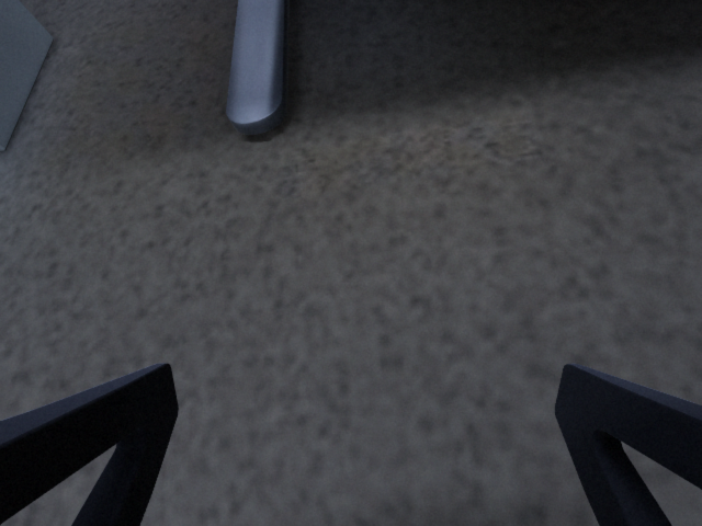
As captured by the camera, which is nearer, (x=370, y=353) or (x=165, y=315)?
(x=370, y=353)

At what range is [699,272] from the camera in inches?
13.42

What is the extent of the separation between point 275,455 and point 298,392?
53mm

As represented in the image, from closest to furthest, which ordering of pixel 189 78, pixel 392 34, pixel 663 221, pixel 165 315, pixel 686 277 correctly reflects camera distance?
pixel 686 277 < pixel 663 221 < pixel 165 315 < pixel 392 34 < pixel 189 78

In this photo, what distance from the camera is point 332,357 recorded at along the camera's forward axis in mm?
373

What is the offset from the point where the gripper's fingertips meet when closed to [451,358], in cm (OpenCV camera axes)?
(8.1, 5.2, 25.4)

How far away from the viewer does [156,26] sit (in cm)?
68.2

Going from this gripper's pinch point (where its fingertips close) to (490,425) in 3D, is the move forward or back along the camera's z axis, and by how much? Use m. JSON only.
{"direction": "forward", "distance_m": 0.226}

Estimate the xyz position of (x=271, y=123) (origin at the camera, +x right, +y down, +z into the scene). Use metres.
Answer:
(-0.094, -0.165, 0.493)

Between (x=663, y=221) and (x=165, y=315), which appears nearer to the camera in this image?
(x=663, y=221)

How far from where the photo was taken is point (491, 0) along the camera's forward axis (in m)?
0.54

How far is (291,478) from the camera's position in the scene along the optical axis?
33.6cm

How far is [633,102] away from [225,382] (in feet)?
1.61

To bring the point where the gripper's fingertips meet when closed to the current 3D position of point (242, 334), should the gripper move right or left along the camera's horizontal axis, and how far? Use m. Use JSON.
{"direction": "left", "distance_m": 0.108}

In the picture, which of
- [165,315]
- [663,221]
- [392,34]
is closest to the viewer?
[663,221]

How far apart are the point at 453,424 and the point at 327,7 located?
58.6 centimetres

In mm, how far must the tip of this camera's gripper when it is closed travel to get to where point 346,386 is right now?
274

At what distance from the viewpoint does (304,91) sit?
21.16 inches

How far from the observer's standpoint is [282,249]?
0.44m

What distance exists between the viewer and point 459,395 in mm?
338

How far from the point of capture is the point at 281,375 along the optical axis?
376mm

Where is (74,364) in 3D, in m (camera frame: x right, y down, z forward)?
(-0.284, 0.104, 0.427)

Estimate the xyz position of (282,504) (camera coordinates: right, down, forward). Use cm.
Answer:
(-5.4, 19.1, 32.9)

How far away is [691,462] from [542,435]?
0.29 meters

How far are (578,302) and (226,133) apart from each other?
44.4 centimetres

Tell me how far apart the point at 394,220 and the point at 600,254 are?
0.615 ft

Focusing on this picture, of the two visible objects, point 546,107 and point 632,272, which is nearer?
point 632,272
